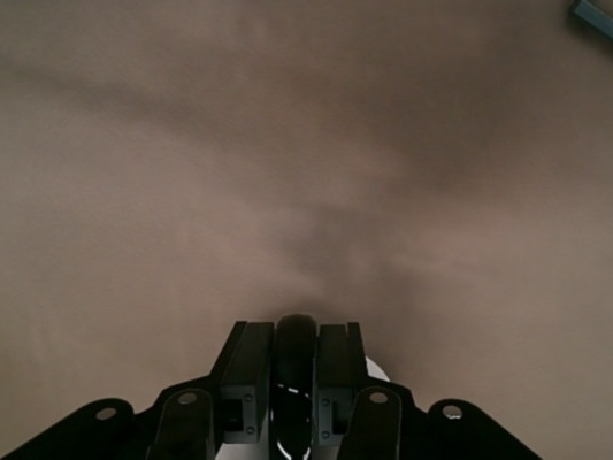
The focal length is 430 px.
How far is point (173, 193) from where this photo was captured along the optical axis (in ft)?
0.627

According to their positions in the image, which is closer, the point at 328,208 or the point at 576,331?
the point at 328,208

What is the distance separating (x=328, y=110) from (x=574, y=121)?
100 mm

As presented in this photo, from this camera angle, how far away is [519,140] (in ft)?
0.566

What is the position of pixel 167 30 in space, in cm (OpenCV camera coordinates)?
(-5.1, -7.4, 16.1)

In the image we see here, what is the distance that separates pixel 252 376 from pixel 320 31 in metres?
0.123

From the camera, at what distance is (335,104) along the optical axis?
0.170 meters

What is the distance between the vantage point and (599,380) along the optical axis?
9.06 inches

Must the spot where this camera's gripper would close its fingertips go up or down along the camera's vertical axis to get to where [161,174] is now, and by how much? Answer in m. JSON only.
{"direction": "up", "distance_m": 0.071}

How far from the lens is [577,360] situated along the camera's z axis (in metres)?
0.224

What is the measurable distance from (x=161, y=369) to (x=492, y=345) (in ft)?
0.589

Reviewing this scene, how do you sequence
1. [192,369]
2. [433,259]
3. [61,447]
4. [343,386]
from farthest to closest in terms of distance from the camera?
[192,369], [433,259], [343,386], [61,447]

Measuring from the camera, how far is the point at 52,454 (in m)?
0.095

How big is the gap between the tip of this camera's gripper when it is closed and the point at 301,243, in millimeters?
50

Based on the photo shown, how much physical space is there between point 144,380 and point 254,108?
0.166m

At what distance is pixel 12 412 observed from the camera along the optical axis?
0.853ft

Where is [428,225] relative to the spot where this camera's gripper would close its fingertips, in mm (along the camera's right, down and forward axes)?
(59, -49, 21)

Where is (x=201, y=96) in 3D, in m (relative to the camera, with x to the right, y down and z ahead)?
(-0.041, -0.053, 0.171)

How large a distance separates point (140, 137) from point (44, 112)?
38 mm

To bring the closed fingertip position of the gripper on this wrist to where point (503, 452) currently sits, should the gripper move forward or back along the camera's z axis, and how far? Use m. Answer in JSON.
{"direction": "back", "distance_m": 0.080}

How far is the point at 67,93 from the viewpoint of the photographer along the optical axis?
0.570ft

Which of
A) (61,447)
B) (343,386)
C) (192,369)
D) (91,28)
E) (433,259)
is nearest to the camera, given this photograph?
(61,447)

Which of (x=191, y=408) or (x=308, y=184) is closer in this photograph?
(x=191, y=408)

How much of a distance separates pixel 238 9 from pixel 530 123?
122mm

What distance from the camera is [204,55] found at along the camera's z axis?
164 mm

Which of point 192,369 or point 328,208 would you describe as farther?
point 192,369

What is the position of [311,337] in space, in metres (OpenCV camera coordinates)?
(0.002, 0.038, 0.153)
